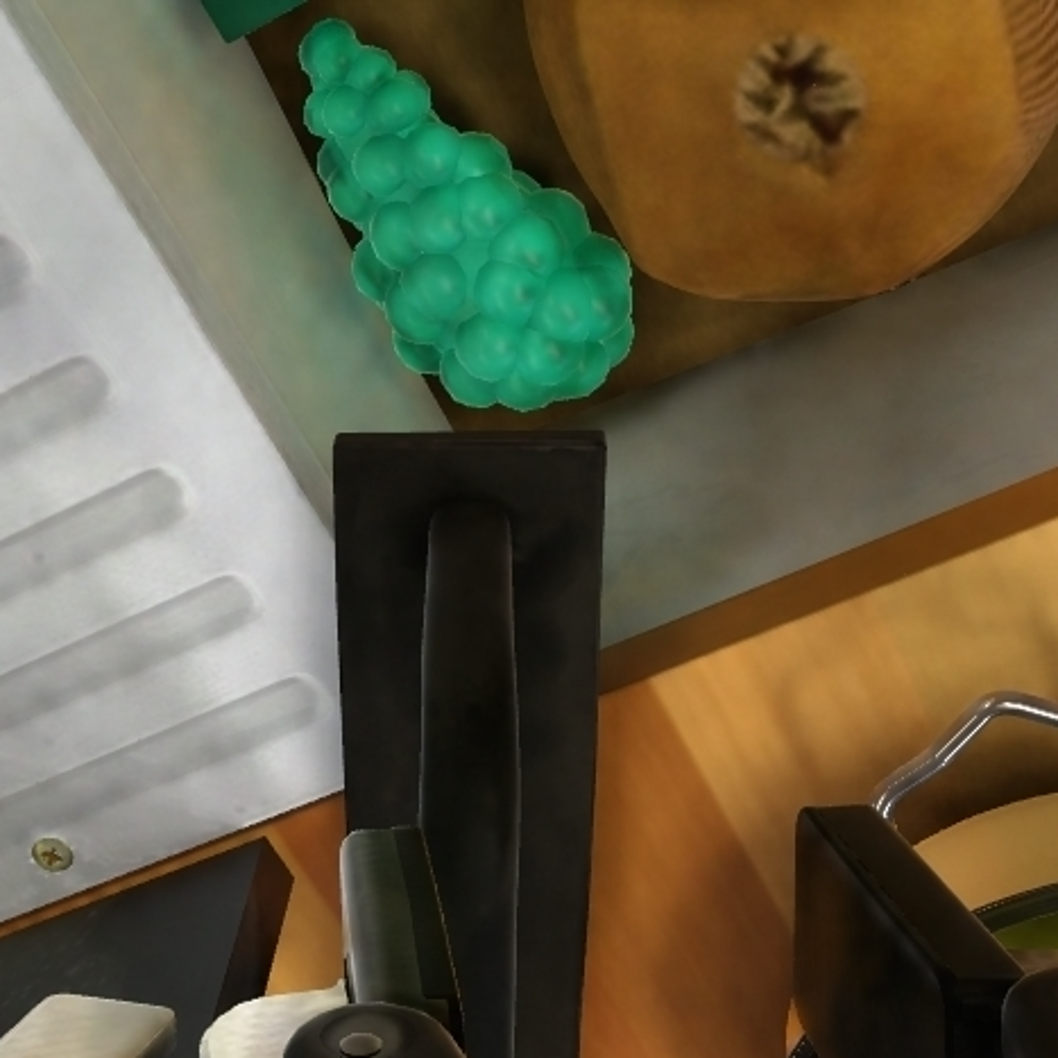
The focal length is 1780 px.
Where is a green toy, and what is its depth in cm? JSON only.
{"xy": [513, 329], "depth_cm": 29.0}
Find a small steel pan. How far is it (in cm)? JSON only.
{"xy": [1000, 862], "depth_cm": 23.1}
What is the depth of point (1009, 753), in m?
0.24
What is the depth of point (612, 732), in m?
0.25
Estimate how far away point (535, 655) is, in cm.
23.5
